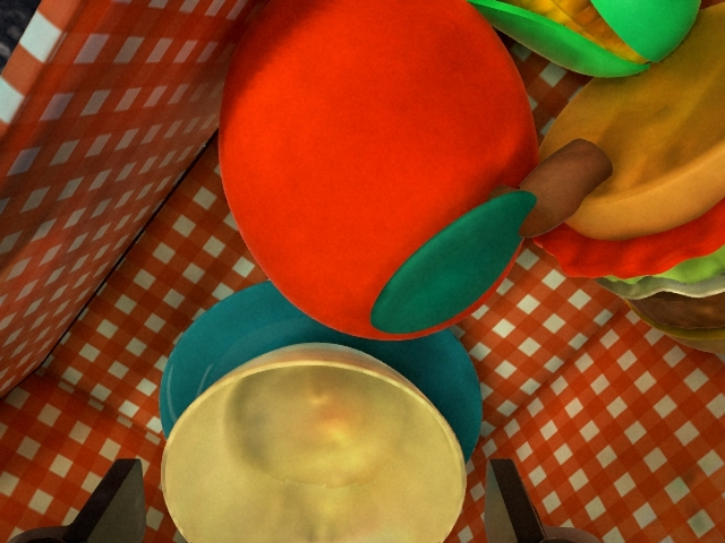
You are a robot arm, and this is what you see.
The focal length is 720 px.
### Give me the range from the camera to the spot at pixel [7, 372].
19.7 centimeters

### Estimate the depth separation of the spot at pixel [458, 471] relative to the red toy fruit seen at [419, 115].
5.9 centimeters

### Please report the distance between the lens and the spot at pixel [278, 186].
13.7 centimeters

